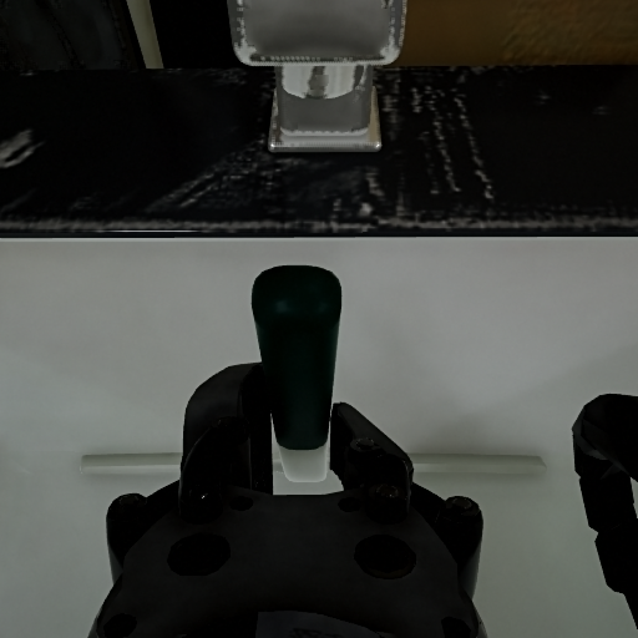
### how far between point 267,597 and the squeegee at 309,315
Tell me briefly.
Around 59 millimetres.

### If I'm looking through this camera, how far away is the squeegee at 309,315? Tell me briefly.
Looks like 131 millimetres.

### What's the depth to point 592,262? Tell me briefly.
Somewhere near 217 millimetres.

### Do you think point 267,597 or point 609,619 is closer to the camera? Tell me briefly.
That would be point 267,597.

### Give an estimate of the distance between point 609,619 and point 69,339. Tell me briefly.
Straight line: 288 millimetres.

